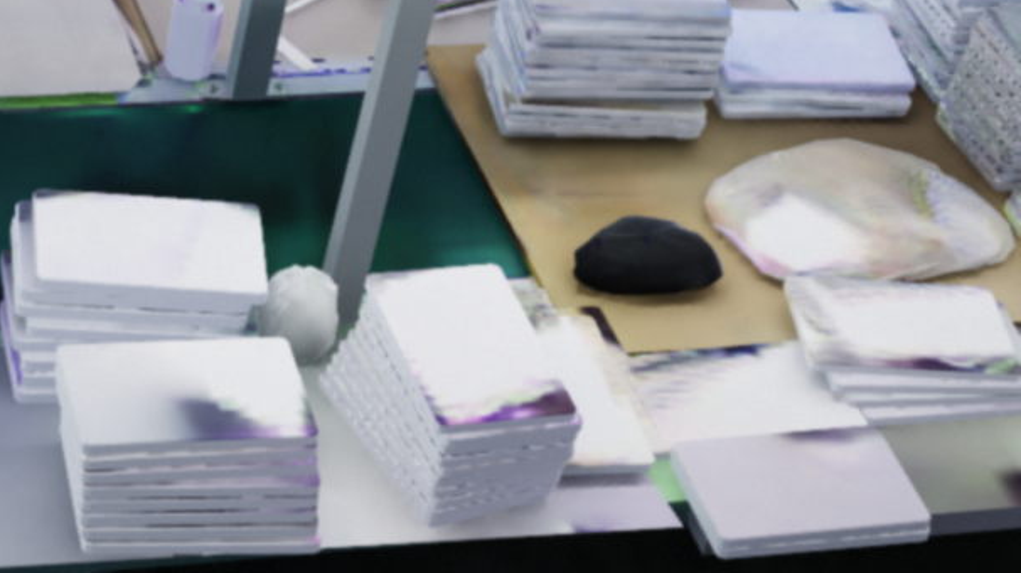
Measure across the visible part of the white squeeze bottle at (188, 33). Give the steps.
Real span ~ 6.1 cm
Edge pixels: (168, 30), (218, 39)
Span in the image = sqrt((218 - 168)**2 + (39 - 30)**2) = 51 px
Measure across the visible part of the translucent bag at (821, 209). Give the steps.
Real span ~ 36.3 cm
Edge pixels: (706, 209), (995, 209)
Span in the image = 995 - 706 = 289 px
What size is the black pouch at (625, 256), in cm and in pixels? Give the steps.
Real span ~ 17.1 cm
Edge pixels: (574, 256), (719, 256)
Span in the image = 719 - 574 = 145 px
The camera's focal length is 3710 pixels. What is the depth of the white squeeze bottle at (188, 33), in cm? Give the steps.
Distance = focal length * real span / span in the image = 3710 * 6.1 / 51 = 443.7 cm
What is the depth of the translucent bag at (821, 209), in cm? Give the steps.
Distance = focal length * real span / span in the image = 3710 * 36.3 / 289 = 466.0 cm
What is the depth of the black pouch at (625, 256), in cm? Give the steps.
Distance = focal length * real span / span in the image = 3710 * 17.1 / 145 = 437.5 cm
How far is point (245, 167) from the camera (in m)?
4.33
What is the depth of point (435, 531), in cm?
384.4
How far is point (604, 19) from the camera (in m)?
4.39
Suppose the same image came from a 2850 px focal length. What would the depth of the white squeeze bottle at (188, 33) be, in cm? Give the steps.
Distance = focal length * real span / span in the image = 2850 * 6.1 / 51 = 340.9 cm
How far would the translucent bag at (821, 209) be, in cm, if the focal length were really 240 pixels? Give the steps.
Distance = focal length * real span / span in the image = 240 * 36.3 / 289 = 30.1 cm
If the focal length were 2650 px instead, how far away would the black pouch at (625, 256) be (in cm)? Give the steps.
Distance = focal length * real span / span in the image = 2650 * 17.1 / 145 = 312.5 cm
